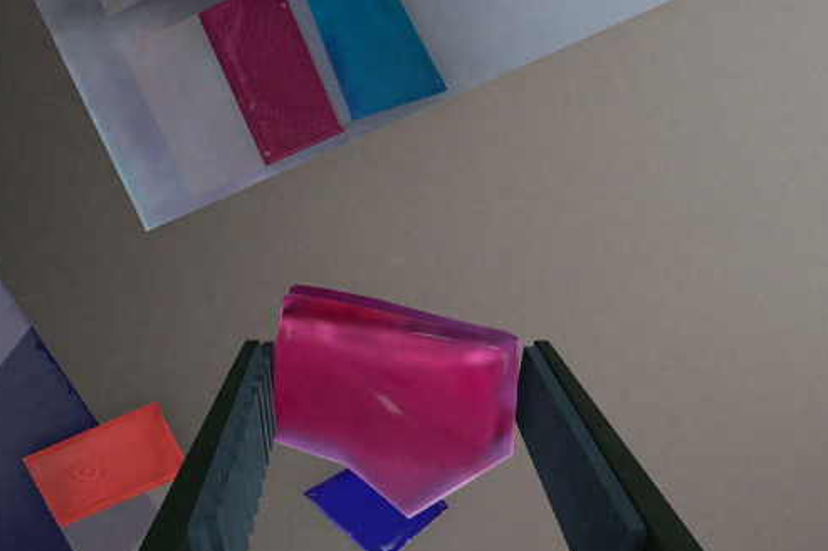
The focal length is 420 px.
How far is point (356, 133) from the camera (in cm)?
16.4
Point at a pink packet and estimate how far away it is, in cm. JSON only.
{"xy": [383, 419], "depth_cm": 10.2}
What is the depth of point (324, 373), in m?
0.099
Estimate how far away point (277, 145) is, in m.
0.161
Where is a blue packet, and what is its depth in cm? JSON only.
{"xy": [353, 2], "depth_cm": 15.4}
